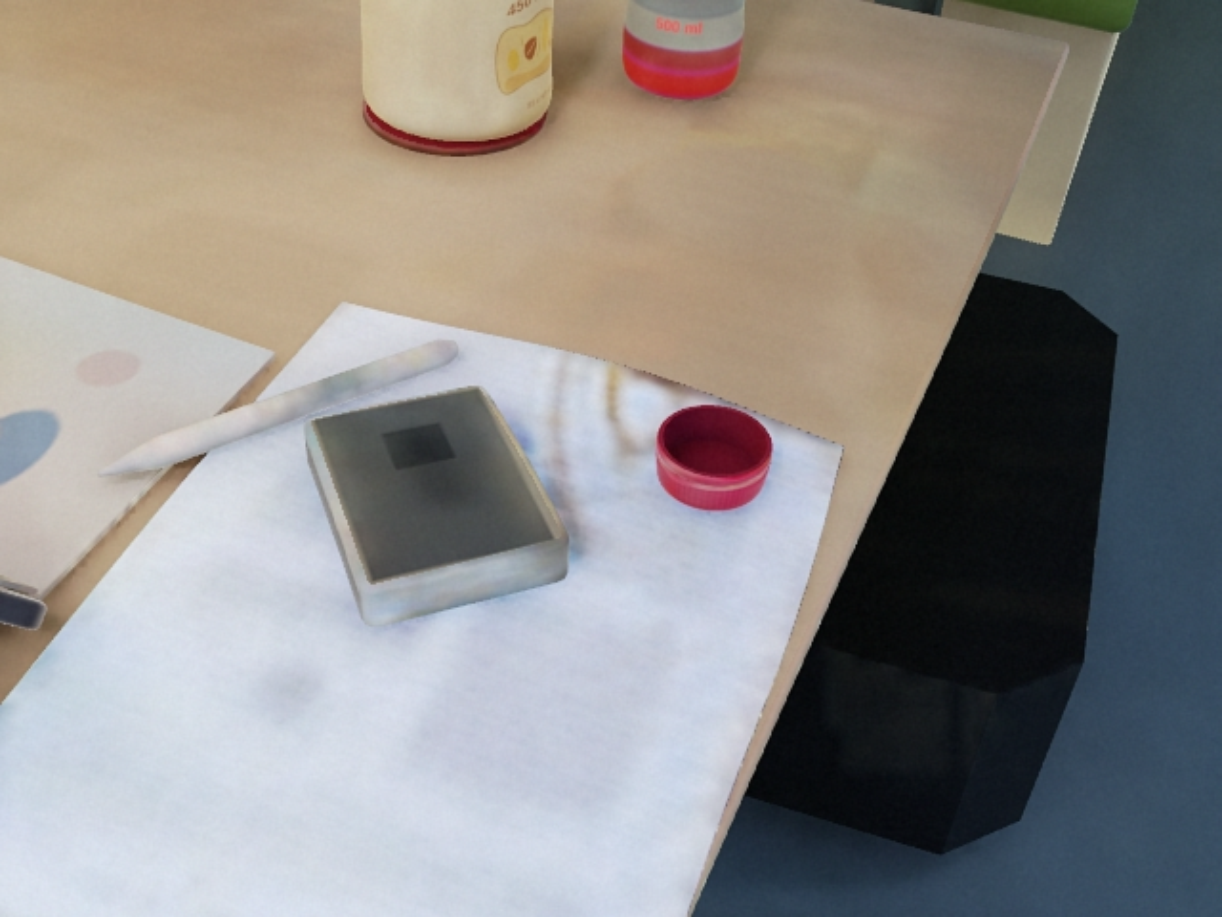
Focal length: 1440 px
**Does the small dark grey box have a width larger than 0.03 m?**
yes

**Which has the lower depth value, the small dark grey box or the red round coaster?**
the small dark grey box

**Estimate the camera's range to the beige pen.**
0.51 m

